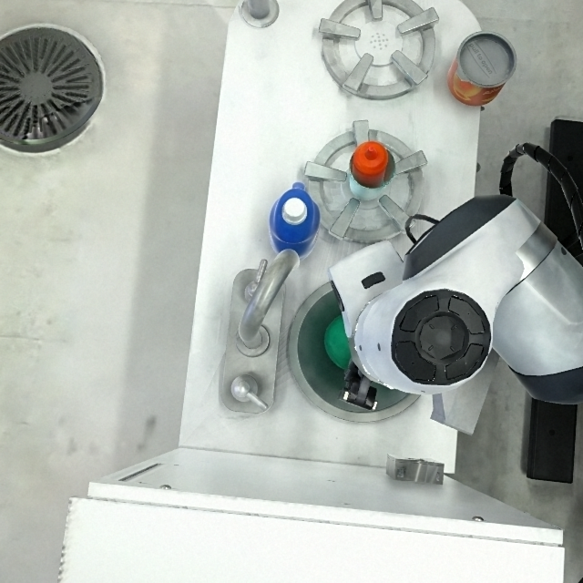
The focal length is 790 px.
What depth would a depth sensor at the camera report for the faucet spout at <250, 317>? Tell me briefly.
It's 72.1 cm away.
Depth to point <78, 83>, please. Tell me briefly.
Depth: 138.4 cm.
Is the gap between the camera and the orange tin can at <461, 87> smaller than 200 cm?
Yes
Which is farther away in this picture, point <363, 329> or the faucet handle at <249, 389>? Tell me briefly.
Farther: the faucet handle at <249, 389>
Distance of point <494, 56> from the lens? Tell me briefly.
Somewhere near 87.0 cm.
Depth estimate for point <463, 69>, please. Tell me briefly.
That's 86.8 cm.
